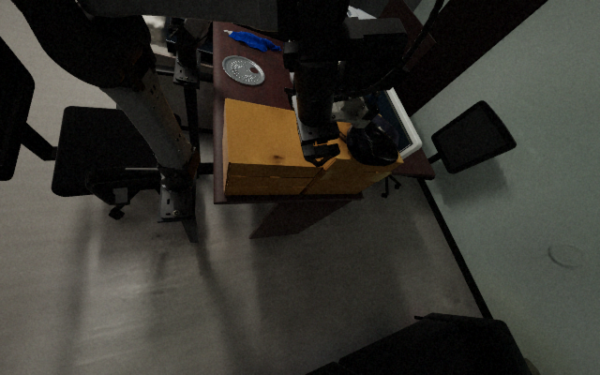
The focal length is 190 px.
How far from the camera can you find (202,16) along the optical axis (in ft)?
0.602

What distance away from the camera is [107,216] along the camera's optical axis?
1.037m

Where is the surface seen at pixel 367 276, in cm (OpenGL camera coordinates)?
(54.6, -71.1, -151.7)

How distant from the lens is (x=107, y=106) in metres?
1.290

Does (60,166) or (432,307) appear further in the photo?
(432,307)

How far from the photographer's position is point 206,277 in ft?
3.592

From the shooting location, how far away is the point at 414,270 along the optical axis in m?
1.735

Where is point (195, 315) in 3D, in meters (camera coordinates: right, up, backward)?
(-0.555, -0.680, -1.003)

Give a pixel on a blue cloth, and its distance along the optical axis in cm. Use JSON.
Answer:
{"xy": [254, 40], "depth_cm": 99.4}

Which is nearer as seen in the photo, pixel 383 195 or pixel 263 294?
pixel 263 294

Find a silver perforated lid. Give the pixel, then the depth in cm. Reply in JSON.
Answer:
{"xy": [230, 64], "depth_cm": 86.3}

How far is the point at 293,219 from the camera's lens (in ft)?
3.332

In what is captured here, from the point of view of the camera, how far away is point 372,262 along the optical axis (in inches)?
62.71

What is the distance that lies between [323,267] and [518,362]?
1090mm

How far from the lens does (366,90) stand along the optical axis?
0.237 m

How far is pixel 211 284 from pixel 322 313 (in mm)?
741

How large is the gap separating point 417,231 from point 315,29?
7.424ft

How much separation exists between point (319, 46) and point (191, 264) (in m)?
1.256

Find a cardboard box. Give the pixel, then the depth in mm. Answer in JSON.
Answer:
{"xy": [256, 189], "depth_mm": 598}

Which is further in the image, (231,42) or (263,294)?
(263,294)
